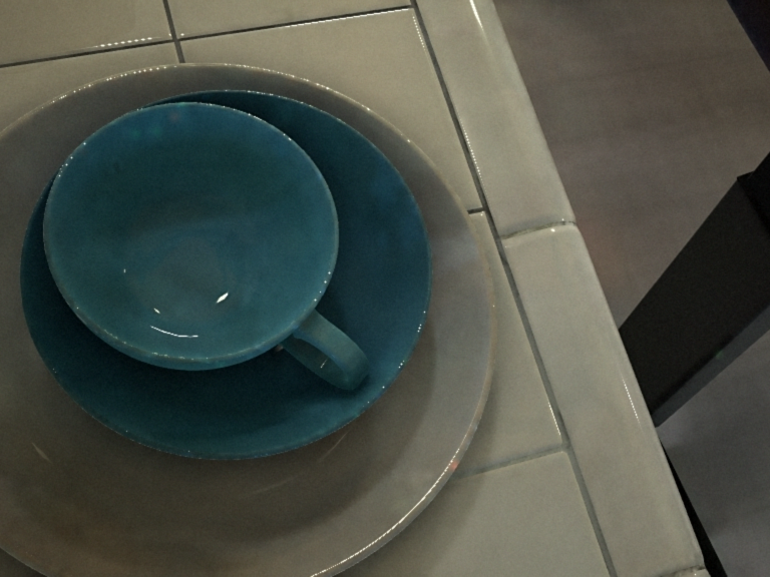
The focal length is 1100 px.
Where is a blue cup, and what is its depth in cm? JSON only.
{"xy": [175, 232], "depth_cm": 43.3}
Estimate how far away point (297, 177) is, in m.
0.417
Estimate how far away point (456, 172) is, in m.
0.489
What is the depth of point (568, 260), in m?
0.478
